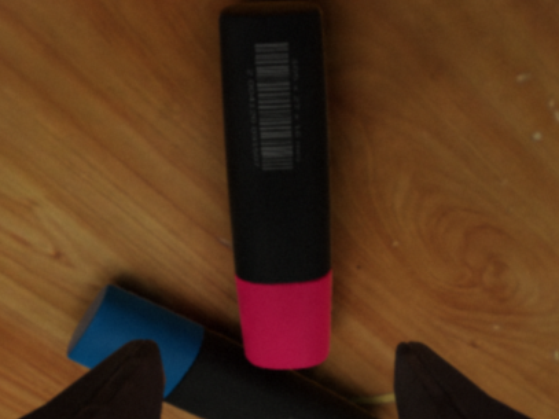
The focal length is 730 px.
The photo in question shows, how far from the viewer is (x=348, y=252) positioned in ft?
0.710

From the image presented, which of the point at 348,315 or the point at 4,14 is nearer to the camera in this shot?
the point at 4,14

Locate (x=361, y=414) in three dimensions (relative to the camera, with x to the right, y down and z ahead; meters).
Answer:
(0.027, 0.067, 0.239)

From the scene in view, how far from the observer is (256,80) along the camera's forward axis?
170 mm

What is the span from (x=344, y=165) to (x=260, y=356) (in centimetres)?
6.1

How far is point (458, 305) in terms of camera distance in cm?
22.7

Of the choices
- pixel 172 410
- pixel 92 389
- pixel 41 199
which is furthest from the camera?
pixel 172 410

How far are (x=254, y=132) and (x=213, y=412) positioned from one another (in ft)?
0.315

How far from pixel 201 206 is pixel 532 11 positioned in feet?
0.333

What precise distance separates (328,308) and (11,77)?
0.343 ft

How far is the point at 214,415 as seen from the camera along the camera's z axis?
0.742 feet

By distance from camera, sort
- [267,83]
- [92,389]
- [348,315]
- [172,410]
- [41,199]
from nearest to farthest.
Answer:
[92,389]
[267,83]
[41,199]
[348,315]
[172,410]

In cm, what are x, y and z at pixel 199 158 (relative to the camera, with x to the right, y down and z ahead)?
(-2.2, -1.4, 20.0)

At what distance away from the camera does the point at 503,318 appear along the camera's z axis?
0.230 meters

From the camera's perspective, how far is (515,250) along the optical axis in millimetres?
216

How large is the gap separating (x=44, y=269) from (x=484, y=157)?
0.432 feet

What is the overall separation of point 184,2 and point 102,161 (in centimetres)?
5.0

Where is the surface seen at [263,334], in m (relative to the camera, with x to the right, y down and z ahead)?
(-0.005, 0.036, 0.209)

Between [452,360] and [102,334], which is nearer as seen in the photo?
[102,334]

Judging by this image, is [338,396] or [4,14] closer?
[4,14]

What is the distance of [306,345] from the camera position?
21.1cm

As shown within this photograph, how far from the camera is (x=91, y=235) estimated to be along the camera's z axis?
0.699 ft

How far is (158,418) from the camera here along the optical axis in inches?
5.60
